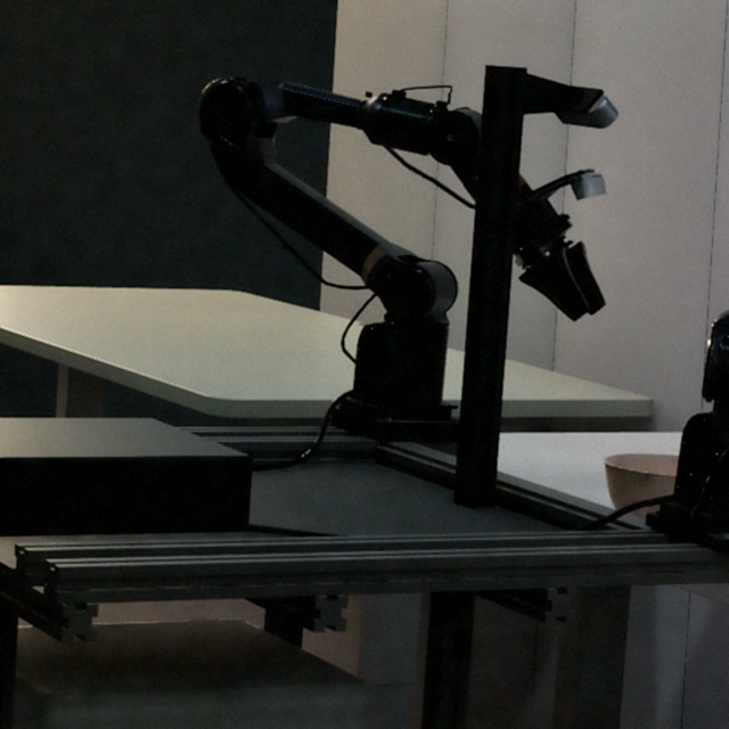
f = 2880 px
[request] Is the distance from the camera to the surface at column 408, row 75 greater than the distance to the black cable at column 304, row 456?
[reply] Yes
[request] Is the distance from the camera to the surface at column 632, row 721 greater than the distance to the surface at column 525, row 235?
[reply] Yes
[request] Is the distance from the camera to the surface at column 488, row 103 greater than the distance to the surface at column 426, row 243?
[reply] No
